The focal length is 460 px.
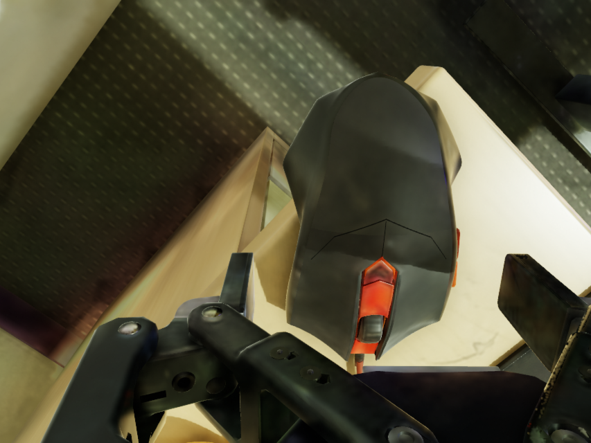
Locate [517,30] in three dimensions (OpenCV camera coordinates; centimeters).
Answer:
(39.2, -33.9, 81.6)

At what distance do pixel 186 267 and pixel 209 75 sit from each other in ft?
1.731

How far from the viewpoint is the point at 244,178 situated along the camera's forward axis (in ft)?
2.055

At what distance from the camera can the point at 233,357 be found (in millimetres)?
98

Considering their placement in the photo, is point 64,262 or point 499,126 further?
point 64,262

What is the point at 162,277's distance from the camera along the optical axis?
615 mm

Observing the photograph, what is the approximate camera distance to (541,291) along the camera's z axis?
0.134m

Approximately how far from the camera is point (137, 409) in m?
0.108

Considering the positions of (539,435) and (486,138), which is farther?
(486,138)

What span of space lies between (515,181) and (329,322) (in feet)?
0.320

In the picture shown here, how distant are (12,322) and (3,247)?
0.170 metres

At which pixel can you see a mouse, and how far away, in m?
[353,262], 0.165 m

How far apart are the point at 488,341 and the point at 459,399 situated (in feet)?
0.481

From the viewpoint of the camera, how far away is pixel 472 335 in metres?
0.219

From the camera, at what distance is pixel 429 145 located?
6.23 inches

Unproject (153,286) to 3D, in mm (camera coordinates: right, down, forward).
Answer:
(-193, 89, 622)

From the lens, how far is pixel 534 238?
0.202m

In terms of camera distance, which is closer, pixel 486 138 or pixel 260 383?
pixel 260 383
